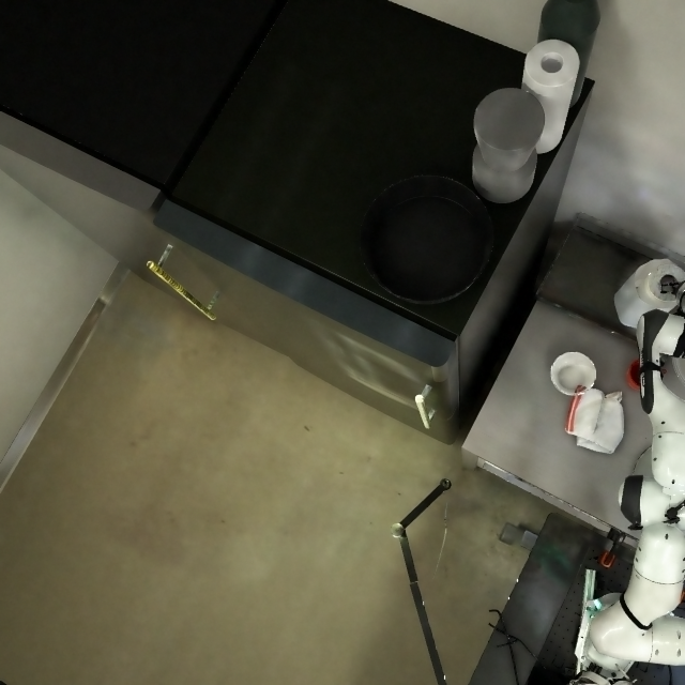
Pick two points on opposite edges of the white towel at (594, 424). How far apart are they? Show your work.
Real span ~ 17.7 cm
Edges: (592, 449), (598, 389)
Span in the image = sqrt((598 - 592)**2 + (449 - 389)**2) = 60 px
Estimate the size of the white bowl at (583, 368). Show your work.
Real span ~ 13.1 cm
Edges: (557, 357), (589, 389)
Span in the image = sqrt((589 - 557)**2 + (389 - 357)**2) = 45 px
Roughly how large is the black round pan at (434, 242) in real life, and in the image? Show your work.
Real span ~ 27.9 cm
Edges: (380, 285), (473, 191)
Span in the image = sqrt((473 - 380)**2 + (285 - 191)**2) = 132 px
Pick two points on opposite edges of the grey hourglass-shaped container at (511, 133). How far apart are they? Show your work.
Real span ~ 11.0 cm
Edges: (477, 144), (535, 146)
Span in the image = sqrt((535 - 477)**2 + (146 - 144)**2) = 58 px
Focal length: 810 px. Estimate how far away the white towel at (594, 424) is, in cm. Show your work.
Distance from the camera = focal length * real span / span in the image = 810 * 17.7 / 60 = 238.9 cm
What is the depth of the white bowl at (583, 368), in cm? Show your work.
Distance from the camera = focal length * real span / span in the image = 810 * 13.1 / 45 = 235.8 cm
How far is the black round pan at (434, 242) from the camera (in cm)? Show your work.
Distance from the camera = focal length * real span / span in the image = 810 * 27.9 / 132 = 171.2 cm
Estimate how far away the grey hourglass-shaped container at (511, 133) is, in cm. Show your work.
Distance from the camera = focal length * real span / span in the image = 810 * 11.0 / 58 = 153.6 cm
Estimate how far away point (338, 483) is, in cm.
341.1
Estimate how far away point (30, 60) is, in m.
2.017
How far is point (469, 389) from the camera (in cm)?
268.1
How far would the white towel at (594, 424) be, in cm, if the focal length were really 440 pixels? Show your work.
Distance from the camera = focal length * real span / span in the image = 440 * 17.7 / 60 = 129.8 cm
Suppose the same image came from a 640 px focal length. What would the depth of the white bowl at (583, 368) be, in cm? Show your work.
Distance from the camera = focal length * real span / span in the image = 640 * 13.1 / 45 = 186.3 cm
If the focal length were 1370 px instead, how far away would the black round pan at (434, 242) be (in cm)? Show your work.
Distance from the camera = focal length * real span / span in the image = 1370 * 27.9 / 132 = 289.6 cm
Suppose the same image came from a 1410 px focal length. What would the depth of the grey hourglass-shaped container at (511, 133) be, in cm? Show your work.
Distance from the camera = focal length * real span / span in the image = 1410 * 11.0 / 58 = 267.4 cm
